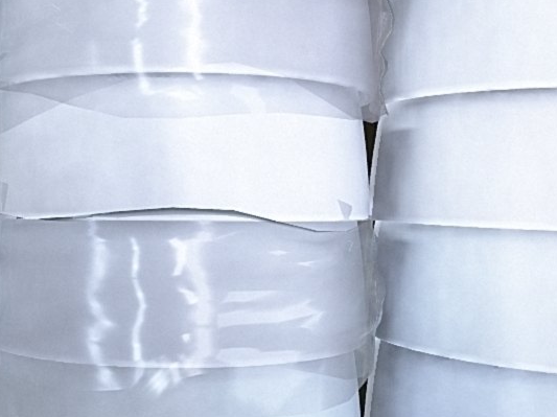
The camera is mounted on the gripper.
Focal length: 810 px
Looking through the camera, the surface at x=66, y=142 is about eight inches away.
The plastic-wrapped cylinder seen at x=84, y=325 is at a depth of seven inches.
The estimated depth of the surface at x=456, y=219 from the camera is nine inches.
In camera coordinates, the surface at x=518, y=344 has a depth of eight inches.
